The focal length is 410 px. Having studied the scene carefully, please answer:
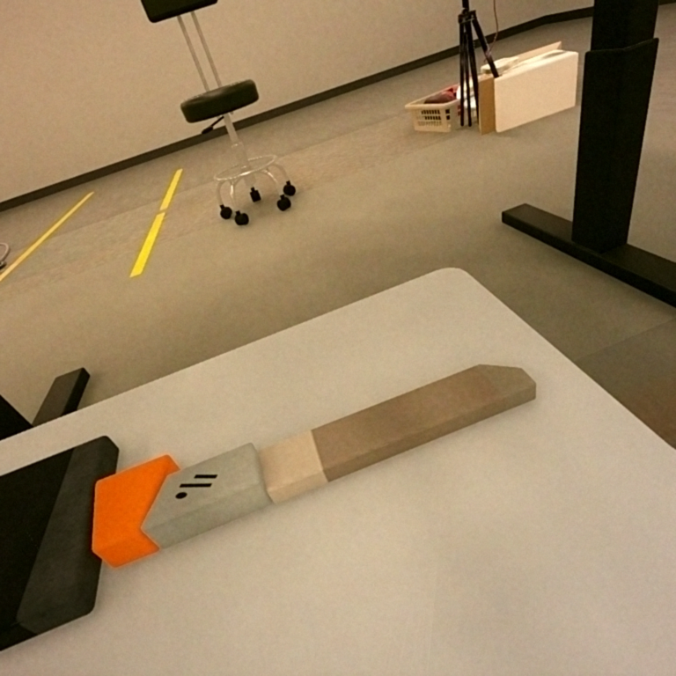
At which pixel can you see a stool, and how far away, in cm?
(223,95), 136.7 cm

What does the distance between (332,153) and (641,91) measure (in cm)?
176.5

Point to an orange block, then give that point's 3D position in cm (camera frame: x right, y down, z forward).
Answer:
(123, 495), at (-18.9, 13.9, 36.2)

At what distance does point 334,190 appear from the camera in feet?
5.466

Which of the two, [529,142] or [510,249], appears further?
[529,142]

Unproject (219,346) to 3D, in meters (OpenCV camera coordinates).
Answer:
(-0.272, 0.019, 0.941)

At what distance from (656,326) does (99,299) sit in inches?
59.08

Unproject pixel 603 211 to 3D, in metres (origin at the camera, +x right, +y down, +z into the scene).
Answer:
(0.476, -0.226, 0.735)

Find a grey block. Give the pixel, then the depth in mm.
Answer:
(225,492), 333 mm

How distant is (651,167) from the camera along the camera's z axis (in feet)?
3.548

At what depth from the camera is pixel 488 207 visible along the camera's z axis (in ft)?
3.785

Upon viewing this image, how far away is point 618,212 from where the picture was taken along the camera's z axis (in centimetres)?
74.0

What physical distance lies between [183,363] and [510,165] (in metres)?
1.200

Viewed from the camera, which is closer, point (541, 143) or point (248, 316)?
point (248, 316)

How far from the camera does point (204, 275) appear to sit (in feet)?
4.278

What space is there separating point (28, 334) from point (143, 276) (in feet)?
1.270

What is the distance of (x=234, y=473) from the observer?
34.6 cm

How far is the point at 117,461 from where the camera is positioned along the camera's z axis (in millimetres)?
443

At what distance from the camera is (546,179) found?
3.944 ft

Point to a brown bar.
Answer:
(366, 429)
